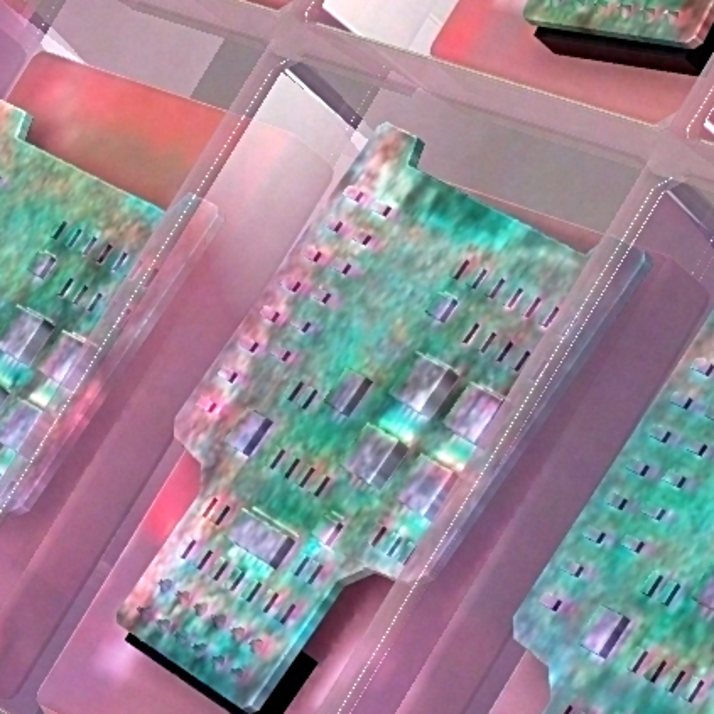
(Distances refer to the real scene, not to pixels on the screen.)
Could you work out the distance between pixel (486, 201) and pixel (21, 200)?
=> About 3.0 inches
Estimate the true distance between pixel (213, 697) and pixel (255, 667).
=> About 0.3 inches
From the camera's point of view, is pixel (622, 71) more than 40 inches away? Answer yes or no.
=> No
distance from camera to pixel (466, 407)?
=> About 22.7 inches
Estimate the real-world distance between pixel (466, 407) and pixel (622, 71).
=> About 2.0 inches
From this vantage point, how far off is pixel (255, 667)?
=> About 22.9 inches
